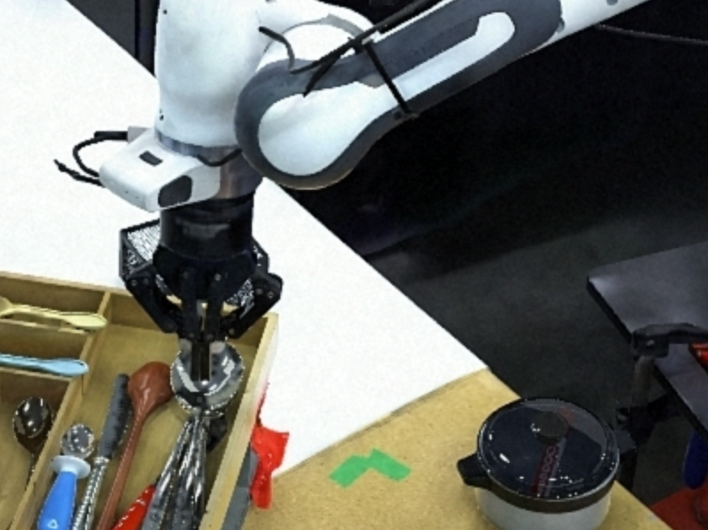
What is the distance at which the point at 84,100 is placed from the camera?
294.7cm

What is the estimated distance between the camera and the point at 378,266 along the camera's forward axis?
3929 mm

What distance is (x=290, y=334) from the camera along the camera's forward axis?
2659mm

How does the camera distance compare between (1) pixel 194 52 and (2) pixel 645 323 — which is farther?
(2) pixel 645 323

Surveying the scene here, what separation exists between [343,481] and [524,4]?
0.623m

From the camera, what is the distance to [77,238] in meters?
2.762

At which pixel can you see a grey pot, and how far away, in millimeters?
(497, 509), 2445 millimeters

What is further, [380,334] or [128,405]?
[380,334]

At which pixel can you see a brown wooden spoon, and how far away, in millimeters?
(149, 397), 2378 millimeters

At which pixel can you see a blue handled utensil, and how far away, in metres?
(61, 491), 2.271 metres

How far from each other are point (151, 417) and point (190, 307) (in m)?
0.148

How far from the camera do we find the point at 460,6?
2.033 m

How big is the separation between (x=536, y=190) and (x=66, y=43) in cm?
121.2

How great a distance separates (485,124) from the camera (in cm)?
395.8

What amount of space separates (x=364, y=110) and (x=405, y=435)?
1.861 feet

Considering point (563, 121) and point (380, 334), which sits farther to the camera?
point (563, 121)

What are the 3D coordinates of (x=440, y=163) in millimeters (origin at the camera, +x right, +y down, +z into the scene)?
(122, -141, 3932)

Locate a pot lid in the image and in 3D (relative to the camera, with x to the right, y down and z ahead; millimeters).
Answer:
(527, 436), at (151, 149, 2439)

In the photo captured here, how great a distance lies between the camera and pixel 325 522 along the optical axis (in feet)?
8.078

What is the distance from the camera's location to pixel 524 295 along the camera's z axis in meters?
3.894

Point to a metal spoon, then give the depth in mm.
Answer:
(208, 397), 2378 mm

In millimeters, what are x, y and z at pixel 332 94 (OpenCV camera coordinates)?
(-16, -124, 2054)
